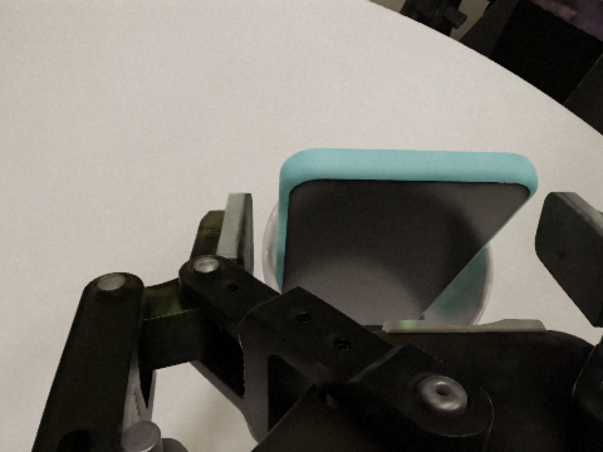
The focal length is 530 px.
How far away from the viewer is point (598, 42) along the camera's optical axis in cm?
42.2

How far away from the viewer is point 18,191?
29.3cm

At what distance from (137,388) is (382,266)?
0.114 meters

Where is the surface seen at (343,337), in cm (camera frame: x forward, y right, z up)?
(8.7, 0.7, -1.8)

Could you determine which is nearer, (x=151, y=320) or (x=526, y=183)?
(x=151, y=320)

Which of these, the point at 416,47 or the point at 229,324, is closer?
the point at 229,324

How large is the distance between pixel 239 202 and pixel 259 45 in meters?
0.240

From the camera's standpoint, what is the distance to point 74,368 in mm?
86

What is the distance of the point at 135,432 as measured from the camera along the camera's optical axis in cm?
7.5

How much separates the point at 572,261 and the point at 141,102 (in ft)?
0.870

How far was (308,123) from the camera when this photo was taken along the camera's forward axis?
328mm

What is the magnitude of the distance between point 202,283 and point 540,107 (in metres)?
0.309

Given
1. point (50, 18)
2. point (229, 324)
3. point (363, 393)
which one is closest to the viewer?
point (363, 393)

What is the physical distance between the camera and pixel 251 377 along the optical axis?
0.100m

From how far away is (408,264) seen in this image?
191 mm

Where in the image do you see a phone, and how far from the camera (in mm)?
(391, 249), 179 mm

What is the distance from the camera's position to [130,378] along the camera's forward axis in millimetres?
87

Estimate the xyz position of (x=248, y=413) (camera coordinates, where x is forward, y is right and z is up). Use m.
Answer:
(0.106, -0.011, -0.038)
